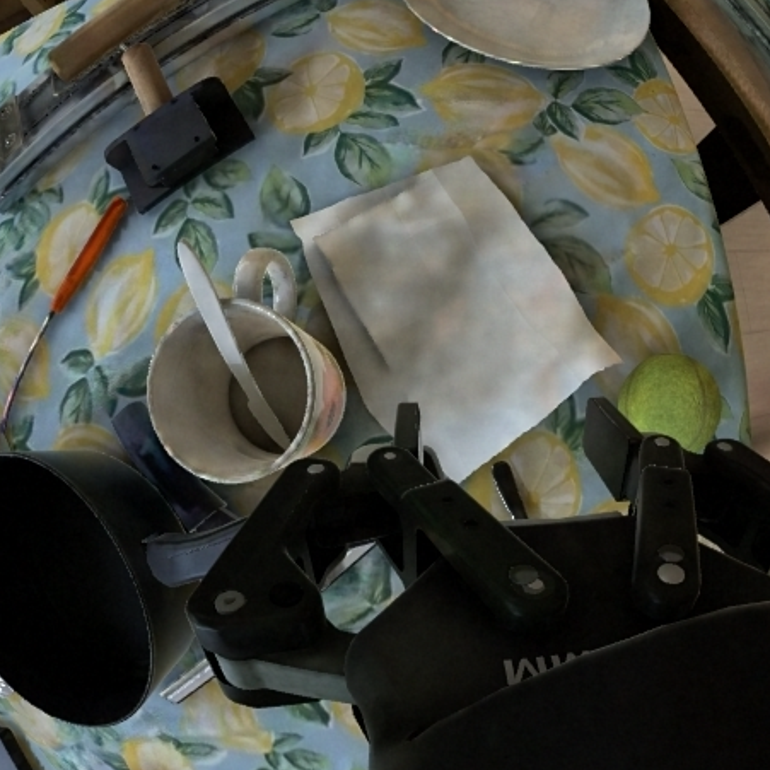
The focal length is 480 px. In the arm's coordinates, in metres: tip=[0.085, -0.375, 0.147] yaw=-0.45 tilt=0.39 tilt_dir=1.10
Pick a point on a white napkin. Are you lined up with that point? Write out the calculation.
White napkin: pixel (407, 301)
Where the gripper would land: (471, 414)
Gap right in the picture ≈ -0.034 m
Gap up in the picture ≈ 0.069 m
Picture right, in the arm's axes = (cos(yaw), sin(yaw)) = (cos(-0.45), sin(-0.45)) = (0.900, -0.435)
Picture up, in the arm's axes = (-sin(yaw), cos(yaw)) = (0.435, 0.900)
Move = gap right × picture right + gap up × picture up = -0.034 × (0.900, -0.435) + 0.069 × (0.435, 0.900) = (-0.001, 0.077) m
Target = tip + move = (0.085, -0.375) + (-0.001, 0.077) = (0.084, -0.298) m
Distance to move = √((-0.001)² + 0.077²) = 0.077 m
Lined up (within 0.02 m)? 0.077 ≥ 0.02, so no
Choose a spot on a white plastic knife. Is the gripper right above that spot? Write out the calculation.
White plastic knife: pixel (262, 414)
Where the gripper would land: (471, 414)
Gap right in the picture ≈ -0.116 m
Gap up in the picture ≈ 0.002 m
Picture right, in the arm's axes = (cos(yaw), sin(yaw)) = (cos(-0.45), sin(-0.45)) = (0.900, -0.435)
Picture up, in the arm's axes = (-sin(yaw), cos(yaw)) = (0.435, 0.900)
Move = gap right × picture right + gap up × picture up = -0.116 × (0.900, -0.435) + 0.002 × (0.435, 0.900) = (-0.104, 0.052) m
Target = tip + move = (0.085, -0.375) + (-0.104, 0.052) = (-0.019, -0.323) m
Distance to move = √((-0.104)² + 0.052²) = 0.116 m
Lined up (within 0.02 m)? 0.116 ≥ 0.02, so no
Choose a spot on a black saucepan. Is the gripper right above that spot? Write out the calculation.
Black saucepan: pixel (81, 649)
Where the gripper would land: (471, 414)
Gap right in the picture ≈ -0.302 m
Gap up in the picture ≈ -0.195 m
Picture right, in the arm's axes = (cos(yaw), sin(yaw)) = (cos(-0.45), sin(-0.45)) = (0.900, -0.435)
Picture up, in the arm's axes = (-sin(yaw), cos(yaw)) = (0.435, 0.900)
Move = gap right × picture right + gap up × picture up = -0.302 × (0.900, -0.435) + (-0.195) × (0.435, 0.900) = (-0.357, -0.044) m
Target = tip + move = (0.085, -0.375) + (-0.357, -0.044) = (-0.272, -0.419) m
Distance to move = √((-0.357)² + (-0.044)²) = 0.360 m
Lined up (within 0.02 m)? 0.360 ≥ 0.02, so no
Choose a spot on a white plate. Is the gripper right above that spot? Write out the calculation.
White plate: pixel (501, 0)
Where the gripper would land: (471, 414)
Gap right in the picture ≈ 0.047 m
Gap up in the picture ≈ 0.335 m
Picture right, in the arm's axes = (cos(yaw), sin(yaw)) = (cos(-0.45), sin(-0.45)) = (0.900, -0.435)
Picture up, in the arm's axes = (-sin(yaw), cos(yaw)) = (0.435, 0.900)
Move = gap right × picture right + gap up × picture up = 0.047 × (0.900, -0.435) + 0.335 × (0.435, 0.900) = (0.188, 0.281) m
Target = tip + move = (0.085, -0.375) + (0.188, 0.281) = (0.273, -0.094) m
Distance to move = √(0.188² + 0.281²) = 0.338 m
Lined up (within 0.02 m)? 0.338 ≥ 0.02, so no
